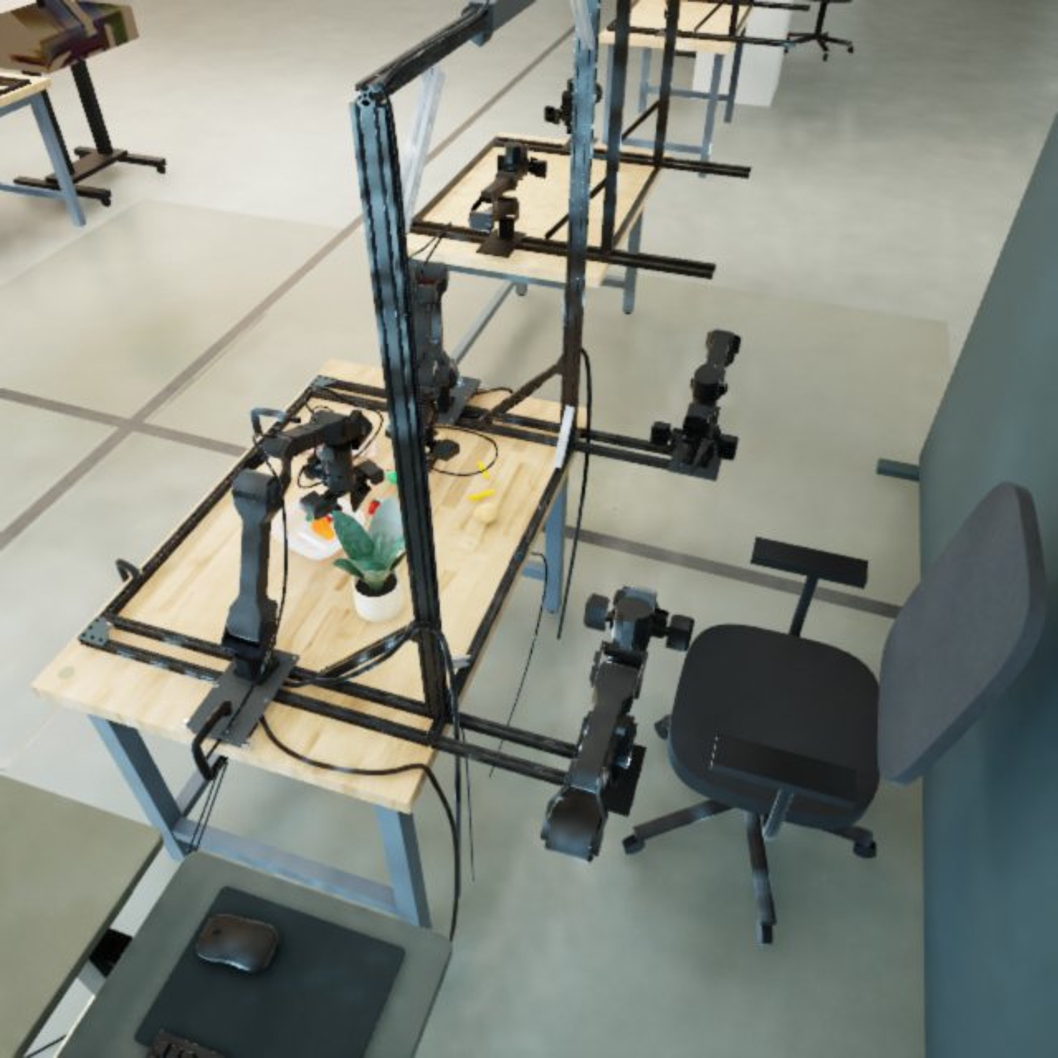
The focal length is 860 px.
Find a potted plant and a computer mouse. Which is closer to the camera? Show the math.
Potted plant: at (384, 605), depth ≈ 174.5 cm
Computer mouse: at (215, 941), depth ≈ 120.2 cm
Compare the depths: 120.2 < 174.5
Answer: computer mouse
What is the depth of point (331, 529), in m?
1.931
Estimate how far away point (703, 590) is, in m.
2.886
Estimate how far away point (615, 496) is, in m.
3.235
